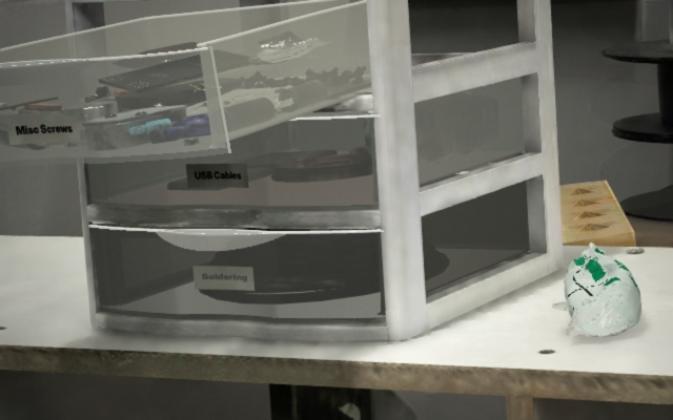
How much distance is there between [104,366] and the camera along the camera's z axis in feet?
3.433

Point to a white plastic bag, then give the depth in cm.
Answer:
[614, 292], 99.5 cm

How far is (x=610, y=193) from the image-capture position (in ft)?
5.252

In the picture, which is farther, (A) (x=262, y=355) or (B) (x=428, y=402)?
(B) (x=428, y=402)

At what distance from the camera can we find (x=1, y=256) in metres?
1.343

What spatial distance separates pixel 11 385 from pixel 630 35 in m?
1.092

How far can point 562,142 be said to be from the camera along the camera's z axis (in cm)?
212.9

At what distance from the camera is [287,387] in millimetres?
2047

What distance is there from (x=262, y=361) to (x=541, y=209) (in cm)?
21.8

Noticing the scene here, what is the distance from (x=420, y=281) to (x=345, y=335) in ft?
0.143

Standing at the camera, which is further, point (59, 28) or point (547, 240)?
point (59, 28)

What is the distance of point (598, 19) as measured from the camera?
2.091 meters

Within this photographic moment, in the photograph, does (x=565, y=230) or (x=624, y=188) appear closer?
(x=565, y=230)

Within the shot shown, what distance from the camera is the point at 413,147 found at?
1.021 metres

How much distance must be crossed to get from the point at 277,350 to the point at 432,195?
0.344ft

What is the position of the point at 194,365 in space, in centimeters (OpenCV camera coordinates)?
(-6.7, 7.3, 102.3)

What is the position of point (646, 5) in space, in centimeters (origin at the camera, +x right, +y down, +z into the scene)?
(29.2, -19.3, 206.7)

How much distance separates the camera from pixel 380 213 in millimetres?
1008
